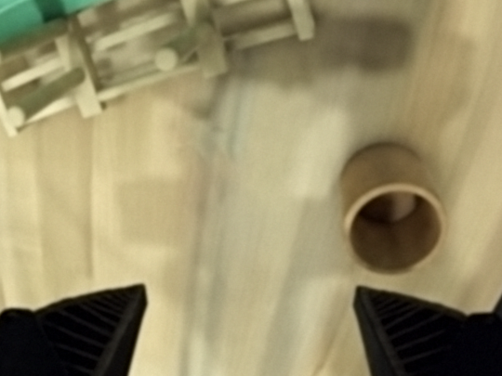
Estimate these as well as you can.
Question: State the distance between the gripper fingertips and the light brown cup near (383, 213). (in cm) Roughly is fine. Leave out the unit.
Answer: 14

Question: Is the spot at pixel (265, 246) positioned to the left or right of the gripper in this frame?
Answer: right

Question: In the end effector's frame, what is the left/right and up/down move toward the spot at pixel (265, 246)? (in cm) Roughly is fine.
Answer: 1 right, 6 down

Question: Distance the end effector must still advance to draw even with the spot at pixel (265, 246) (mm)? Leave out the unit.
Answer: 122

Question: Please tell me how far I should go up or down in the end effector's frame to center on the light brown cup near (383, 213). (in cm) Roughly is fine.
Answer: 3 down

